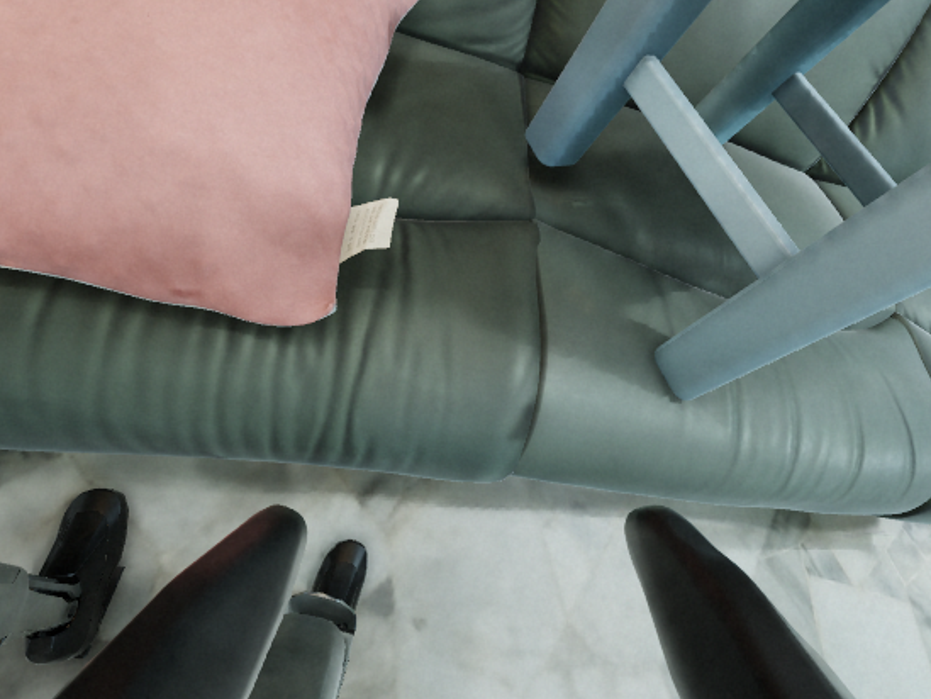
Input: The gripper tips — how far from the pink pillow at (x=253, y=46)? Round it. Use a full sentence.
Output: Measured from the fingertips, the pink pillow is 31 cm away.
Input: From the wrist camera view, how far is point (x=404, y=97) from the fingertips? Round it. Use a full sentence.
Output: The distance separating point (x=404, y=97) from the fingertips is 45 cm.
Input: whats the distance to point (x=345, y=136) from the gripper fingers
Round it. Tell me briefly.
Output: Straight-line range from the fingertips to point (x=345, y=136): 28 cm.
Input: Must the jaws be moved left so they line up with point (x=743, y=399)? True or false?
Output: false
Input: After going 17 cm forward, am I still short of point (x=743, y=399)? True or false?
Output: true
